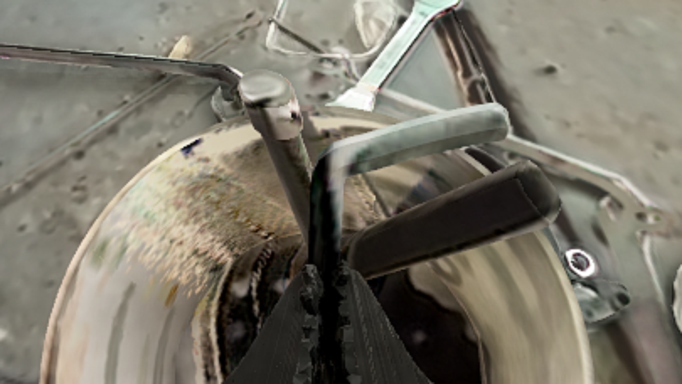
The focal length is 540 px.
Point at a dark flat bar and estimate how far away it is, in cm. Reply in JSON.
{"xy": [529, 209], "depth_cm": 12.2}
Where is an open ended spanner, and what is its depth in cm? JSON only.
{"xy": [379, 69], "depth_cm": 33.8}
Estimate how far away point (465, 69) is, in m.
0.34
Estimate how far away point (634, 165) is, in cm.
30.6
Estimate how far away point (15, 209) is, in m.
0.31
